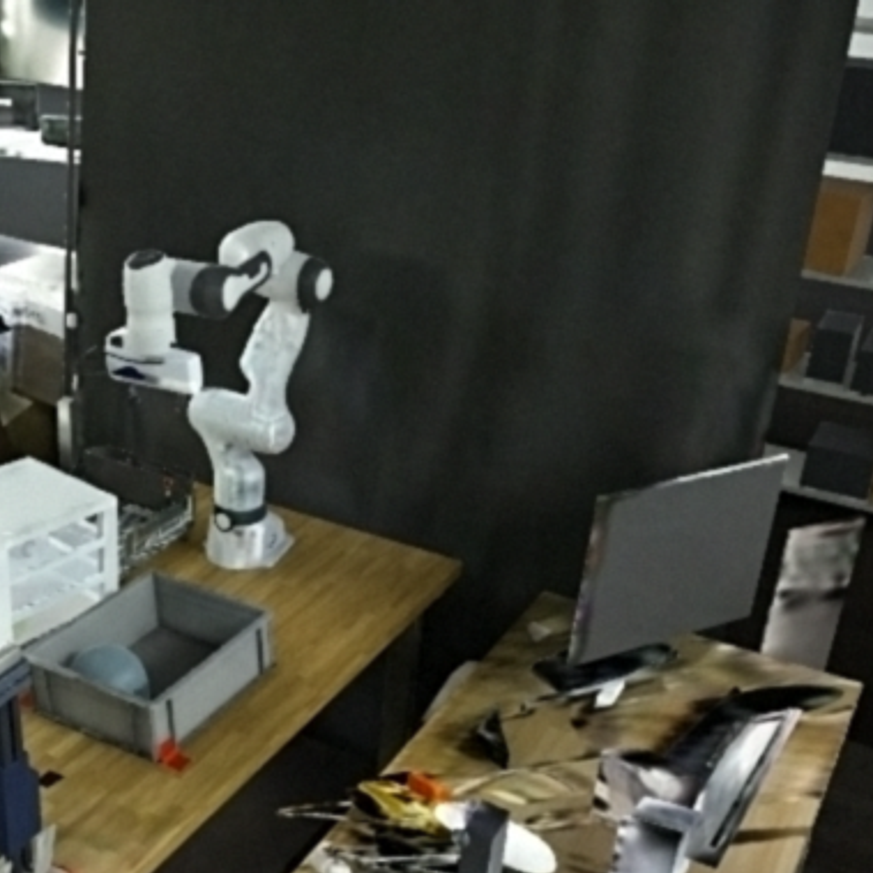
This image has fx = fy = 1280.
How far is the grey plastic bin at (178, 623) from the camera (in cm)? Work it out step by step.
True size ≈ 43.3 cm
Edge pixels: (62, 725), (251, 603)
Size in the image = sqrt((251 - 62)^2 + (725 - 603)^2) = 225 px
Distance = focal length * true size / size in the image = 1280 * 43.3 / 225 = 246.3 cm
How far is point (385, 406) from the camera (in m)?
2.972
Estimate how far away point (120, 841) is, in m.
2.057
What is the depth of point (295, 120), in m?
2.803
